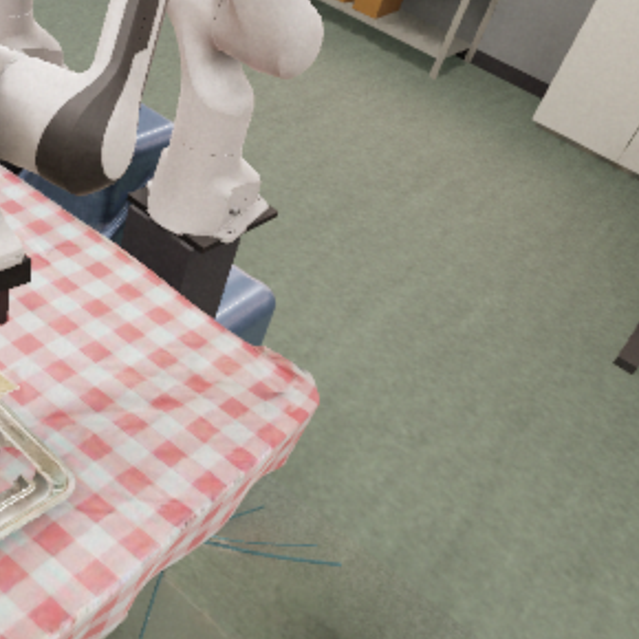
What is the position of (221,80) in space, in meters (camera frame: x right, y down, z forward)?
(-0.146, -0.342, 1.176)

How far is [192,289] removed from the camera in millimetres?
1353

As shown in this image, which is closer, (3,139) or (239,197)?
(3,139)

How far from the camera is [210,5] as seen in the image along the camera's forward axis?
3.606 ft

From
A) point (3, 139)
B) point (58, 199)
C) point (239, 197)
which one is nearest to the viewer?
point (3, 139)

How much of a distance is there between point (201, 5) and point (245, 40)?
0.085 meters

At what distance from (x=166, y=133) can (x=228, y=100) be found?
1.119 feet

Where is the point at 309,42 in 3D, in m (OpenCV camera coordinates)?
(-0.019, -0.360, 1.089)

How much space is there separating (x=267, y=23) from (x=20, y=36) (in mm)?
586

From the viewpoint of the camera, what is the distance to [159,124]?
1481mm

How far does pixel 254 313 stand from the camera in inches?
70.96

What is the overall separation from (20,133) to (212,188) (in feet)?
1.910

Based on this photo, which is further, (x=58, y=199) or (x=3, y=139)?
(x=58, y=199)

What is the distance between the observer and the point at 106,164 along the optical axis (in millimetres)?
689

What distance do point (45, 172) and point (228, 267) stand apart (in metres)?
0.731

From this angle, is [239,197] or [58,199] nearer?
[239,197]

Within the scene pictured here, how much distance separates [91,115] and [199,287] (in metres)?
0.713

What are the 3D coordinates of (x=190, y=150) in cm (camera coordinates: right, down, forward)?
(-19.8, -25.1, 121.3)

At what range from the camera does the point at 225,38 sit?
3.635ft

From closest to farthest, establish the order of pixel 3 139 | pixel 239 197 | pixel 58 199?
1. pixel 3 139
2. pixel 239 197
3. pixel 58 199

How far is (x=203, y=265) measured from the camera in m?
1.335

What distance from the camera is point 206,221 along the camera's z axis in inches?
50.32

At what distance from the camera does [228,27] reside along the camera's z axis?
3.588 feet
